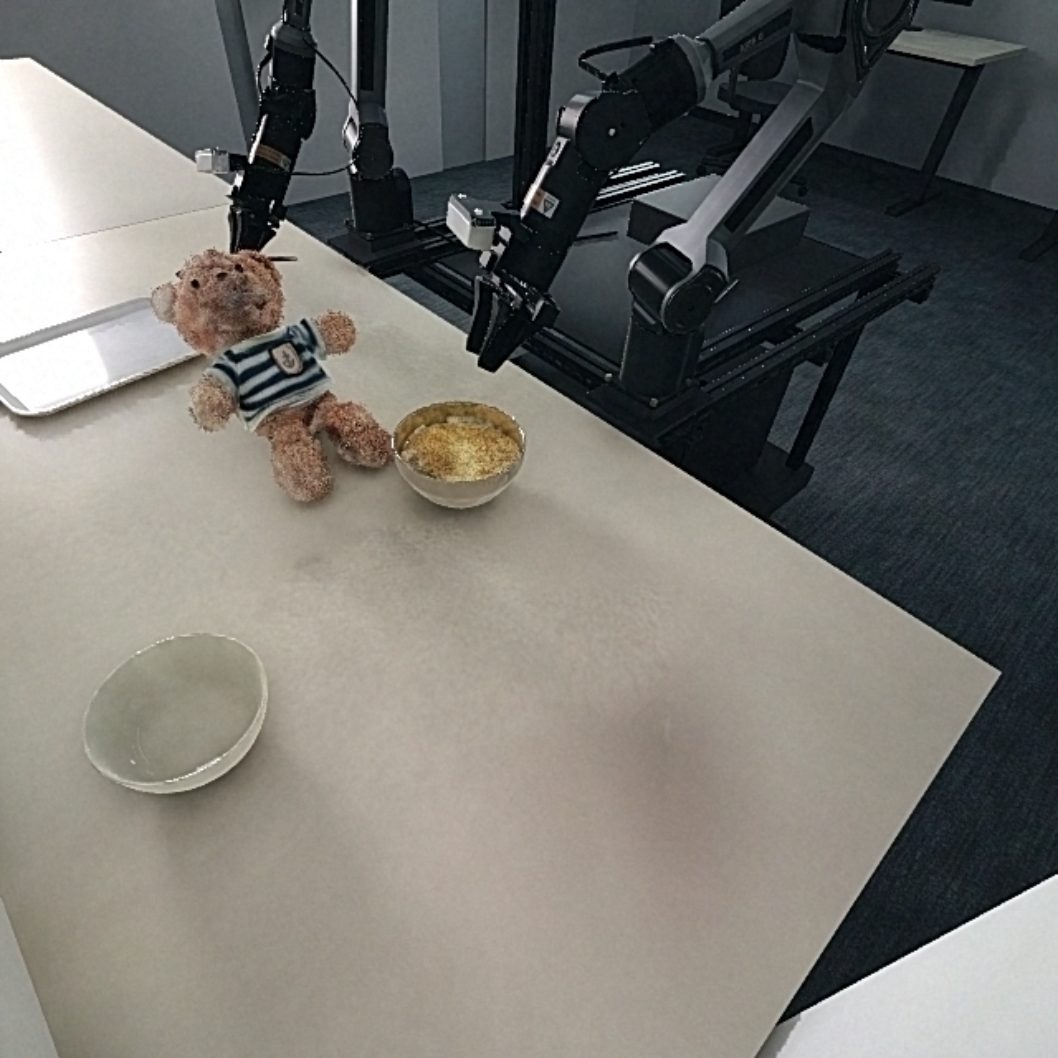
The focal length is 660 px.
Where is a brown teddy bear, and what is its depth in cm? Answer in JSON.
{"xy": [225, 301], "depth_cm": 69.2}
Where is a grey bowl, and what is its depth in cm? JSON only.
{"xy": [458, 495], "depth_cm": 65.2}
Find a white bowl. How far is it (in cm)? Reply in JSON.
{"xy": [176, 688], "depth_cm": 52.3}
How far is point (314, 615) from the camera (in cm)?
60.2
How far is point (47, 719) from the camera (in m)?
0.517
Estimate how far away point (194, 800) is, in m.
0.480
